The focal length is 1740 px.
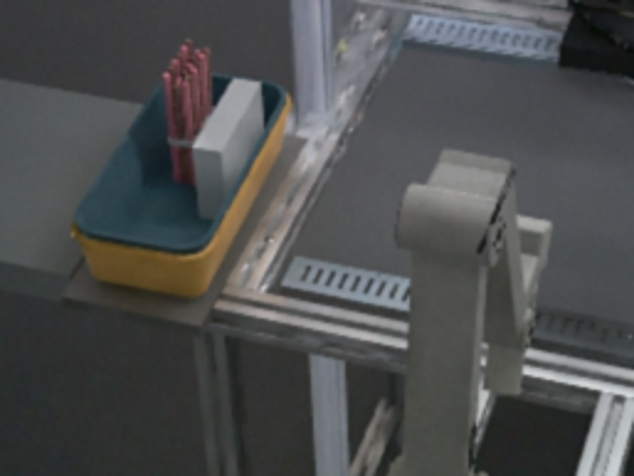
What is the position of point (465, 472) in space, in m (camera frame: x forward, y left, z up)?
(1.039, -0.088, -0.139)

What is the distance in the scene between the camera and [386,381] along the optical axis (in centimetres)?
215.3

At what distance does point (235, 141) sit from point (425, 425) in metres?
0.50

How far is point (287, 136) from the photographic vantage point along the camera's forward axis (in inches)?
62.72

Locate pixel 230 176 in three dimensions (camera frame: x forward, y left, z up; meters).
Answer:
(1.479, 0.073, 0.052)

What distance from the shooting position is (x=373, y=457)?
6.897 ft

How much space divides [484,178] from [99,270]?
0.53 metres

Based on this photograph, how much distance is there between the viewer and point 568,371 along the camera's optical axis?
4.486 ft

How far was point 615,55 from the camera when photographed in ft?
5.36

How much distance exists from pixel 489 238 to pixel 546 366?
0.45m

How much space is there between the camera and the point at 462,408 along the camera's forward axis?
1.01 m

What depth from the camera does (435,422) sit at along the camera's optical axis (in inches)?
40.39

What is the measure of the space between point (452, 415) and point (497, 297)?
0.10 metres

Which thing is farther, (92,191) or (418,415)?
(92,191)

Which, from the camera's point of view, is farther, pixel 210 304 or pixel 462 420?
pixel 210 304

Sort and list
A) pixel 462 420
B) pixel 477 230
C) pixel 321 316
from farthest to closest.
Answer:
pixel 321 316 > pixel 462 420 > pixel 477 230

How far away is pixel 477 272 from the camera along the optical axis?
3.162 ft
